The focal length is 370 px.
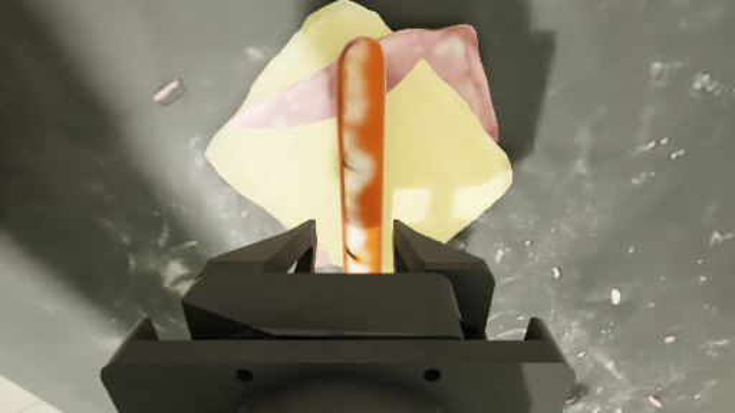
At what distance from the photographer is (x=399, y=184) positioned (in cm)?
21.7

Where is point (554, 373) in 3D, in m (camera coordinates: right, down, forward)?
(0.040, 0.035, 0.079)

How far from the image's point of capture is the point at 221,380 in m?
0.080

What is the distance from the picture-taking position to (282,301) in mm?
95

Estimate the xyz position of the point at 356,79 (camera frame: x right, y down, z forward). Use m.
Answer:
(-0.005, -0.054, 0.156)

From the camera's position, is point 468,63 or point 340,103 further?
point 468,63

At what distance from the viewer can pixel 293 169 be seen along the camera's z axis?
20.6 cm

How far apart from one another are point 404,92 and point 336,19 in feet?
0.156

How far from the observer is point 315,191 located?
0.214 metres

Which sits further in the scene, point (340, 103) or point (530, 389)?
point (340, 103)

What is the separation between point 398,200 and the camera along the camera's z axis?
0.222 metres

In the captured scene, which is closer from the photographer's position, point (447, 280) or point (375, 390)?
point (375, 390)

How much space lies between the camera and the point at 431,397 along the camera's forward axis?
0.271ft

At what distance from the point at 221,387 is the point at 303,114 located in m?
0.141

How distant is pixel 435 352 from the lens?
79 millimetres

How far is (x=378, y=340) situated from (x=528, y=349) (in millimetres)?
33

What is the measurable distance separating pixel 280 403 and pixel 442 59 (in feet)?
0.554
